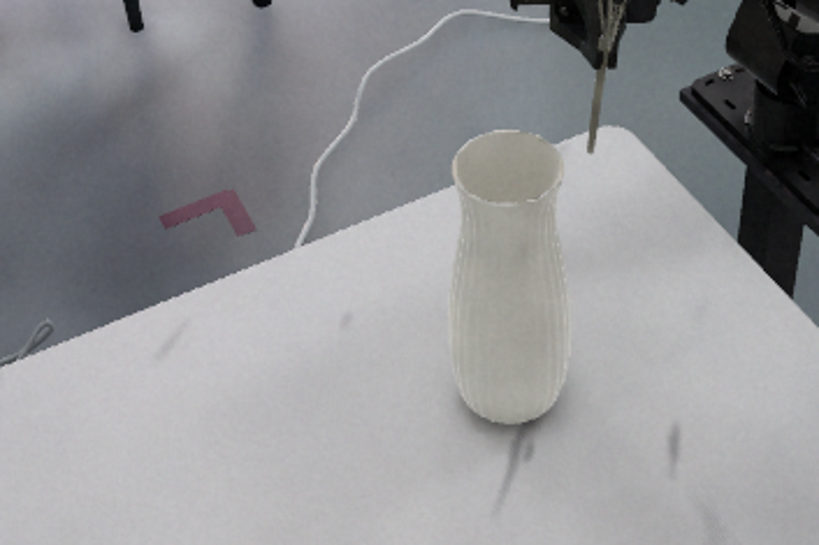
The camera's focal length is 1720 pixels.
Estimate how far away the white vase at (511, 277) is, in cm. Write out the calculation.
Physical size ≈ 8.6 cm
Edges: (450, 277), (568, 277)
Size in the image = 568 - 450 = 118 px
Depth = focal length × physical size / size in the image = 1720 × 8.6 / 118 = 125.4 cm
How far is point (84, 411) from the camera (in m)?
1.352
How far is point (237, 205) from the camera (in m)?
2.563
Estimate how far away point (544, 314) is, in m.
1.247
